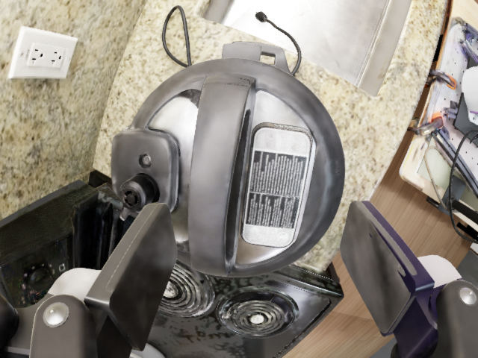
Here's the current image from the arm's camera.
Which of the two, the point at <192, 242> or the point at <3, 256>, is closer to the fingers of the gripper?
The point at <192, 242>.

Which way is the point at <157, 159> from the fingertips, left or right, and how far? Give it in centimetres. Round it. Don't use digits.
Eight centimetres left.

How far forward, along the gripper's axis, is the point at <157, 159> from the tips of the jaws? Give it in centimetres. Round it. Don't use digits.
Twelve centimetres.

